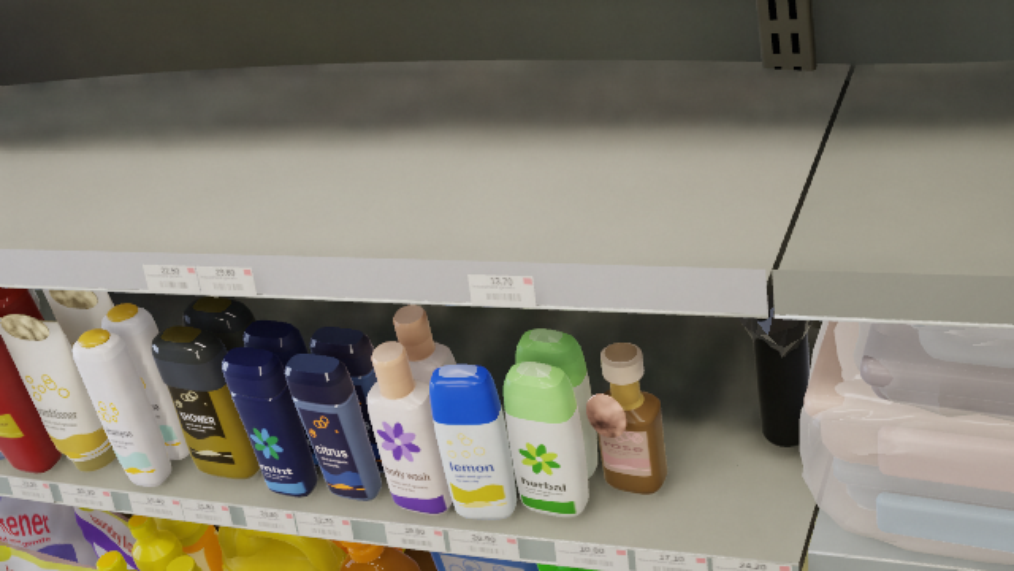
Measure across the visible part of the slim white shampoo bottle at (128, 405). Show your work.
Real size: about 5.0 cm
Edge pixels: (99, 418), (148, 397)
Apparent size = sqrt((148 - 99)^2 + (418 - 397)^2) = 53 px
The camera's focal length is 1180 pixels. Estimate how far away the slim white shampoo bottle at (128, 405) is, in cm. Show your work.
Depth = focal length * real size / apparent size = 1180 * 5.0 / 53 = 111.3 cm
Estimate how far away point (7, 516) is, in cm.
138.3
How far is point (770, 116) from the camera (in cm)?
92.1
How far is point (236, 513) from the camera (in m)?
1.081
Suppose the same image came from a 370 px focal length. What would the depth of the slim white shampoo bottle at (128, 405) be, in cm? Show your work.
Depth = focal length * real size / apparent size = 370 * 5.0 / 53 = 34.9 cm
